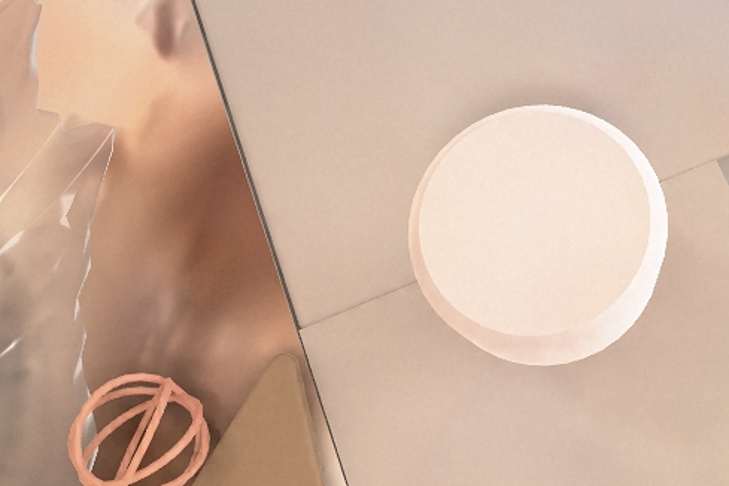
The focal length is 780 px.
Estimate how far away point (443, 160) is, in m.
0.230
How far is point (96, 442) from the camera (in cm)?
32.3
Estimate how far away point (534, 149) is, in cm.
22.6
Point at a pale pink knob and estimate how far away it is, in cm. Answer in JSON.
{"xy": [501, 231], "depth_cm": 22.3}
